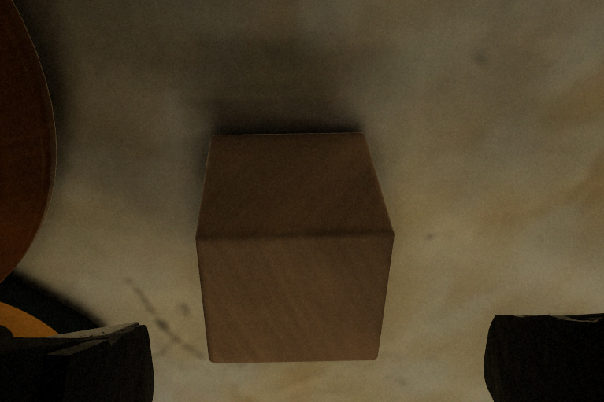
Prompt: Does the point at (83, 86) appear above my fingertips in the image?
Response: yes

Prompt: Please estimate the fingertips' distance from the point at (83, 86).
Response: 0.057 meters

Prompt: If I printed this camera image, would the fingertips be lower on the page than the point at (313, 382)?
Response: no

